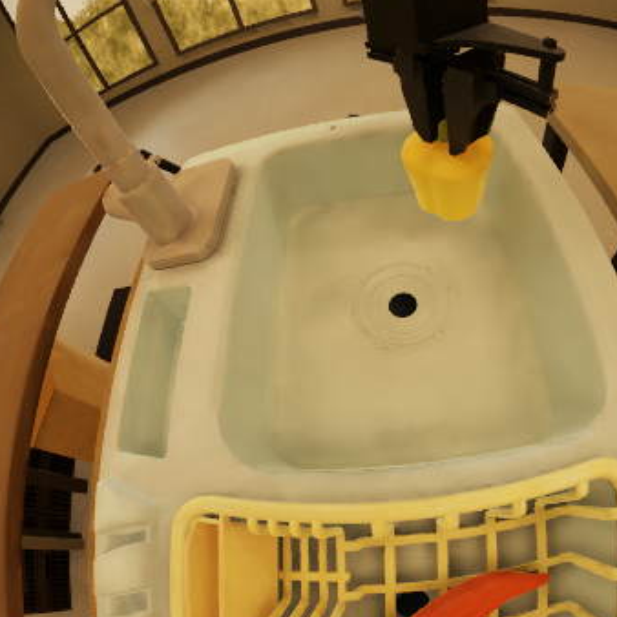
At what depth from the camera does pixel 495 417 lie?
0.160 meters

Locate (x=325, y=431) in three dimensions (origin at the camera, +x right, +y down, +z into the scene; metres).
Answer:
(0.009, 0.068, 0.183)

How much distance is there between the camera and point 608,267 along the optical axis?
0.119 meters

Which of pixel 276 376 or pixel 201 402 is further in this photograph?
pixel 276 376

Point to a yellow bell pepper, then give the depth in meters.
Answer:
(446, 194), 0.159 meters

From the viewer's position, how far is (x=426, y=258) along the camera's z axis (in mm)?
218

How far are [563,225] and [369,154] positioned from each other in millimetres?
140

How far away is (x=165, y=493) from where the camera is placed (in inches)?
5.10

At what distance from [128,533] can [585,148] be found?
51.7cm

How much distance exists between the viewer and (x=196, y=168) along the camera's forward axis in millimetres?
223

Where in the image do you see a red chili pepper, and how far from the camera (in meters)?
(470, 605), 0.093 meters

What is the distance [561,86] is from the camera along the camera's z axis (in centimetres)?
33.9

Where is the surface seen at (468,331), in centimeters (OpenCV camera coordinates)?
(9.3, 1.4, 18.7)

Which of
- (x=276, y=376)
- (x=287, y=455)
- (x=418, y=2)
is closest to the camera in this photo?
(x=418, y=2)

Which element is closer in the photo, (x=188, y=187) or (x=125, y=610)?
(x=125, y=610)

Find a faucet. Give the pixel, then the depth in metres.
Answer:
[190, 212], 0.192 metres

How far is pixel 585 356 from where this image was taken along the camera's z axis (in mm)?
117

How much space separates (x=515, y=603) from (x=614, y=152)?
1.475ft

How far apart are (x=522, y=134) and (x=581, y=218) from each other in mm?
77

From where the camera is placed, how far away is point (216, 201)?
0.196m
